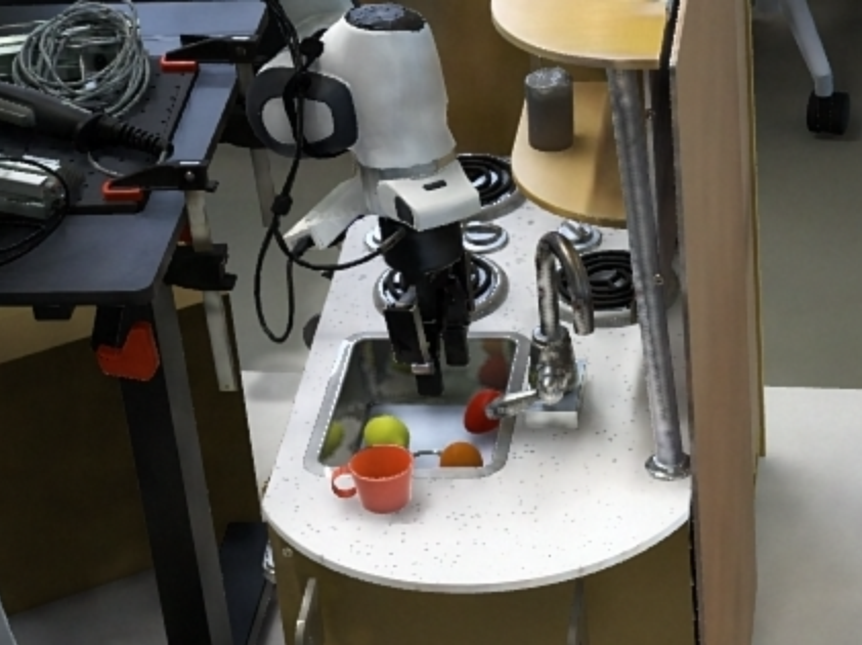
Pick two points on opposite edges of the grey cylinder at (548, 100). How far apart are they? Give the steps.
Real size ≈ 7.3 cm
Edges: (548, 68), (548, 151)
Size in the image = 151 - 68 = 83 px
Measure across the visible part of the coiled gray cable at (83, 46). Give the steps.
Real size ≈ 11.9 cm
Edges: (34, 29), (143, 67)
Size in the image = √((143 - 34)² + (67 - 29)²) = 115 px
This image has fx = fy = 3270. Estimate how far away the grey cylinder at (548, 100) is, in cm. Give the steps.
Depth = focal length · real size / size in the image = 3270 · 7.3 / 83 = 287.6 cm
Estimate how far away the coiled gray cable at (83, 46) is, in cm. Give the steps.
Depth = focal length · real size / size in the image = 3270 · 11.9 / 115 = 338.4 cm
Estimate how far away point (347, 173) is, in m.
4.623
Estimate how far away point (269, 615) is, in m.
3.766
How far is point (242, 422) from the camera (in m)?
3.809
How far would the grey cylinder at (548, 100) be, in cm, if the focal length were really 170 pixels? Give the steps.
Depth = focal length · real size / size in the image = 170 · 7.3 / 83 = 15.0 cm
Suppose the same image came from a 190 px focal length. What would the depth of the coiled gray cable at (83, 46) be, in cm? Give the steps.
Depth = focal length · real size / size in the image = 190 · 11.9 / 115 = 19.7 cm
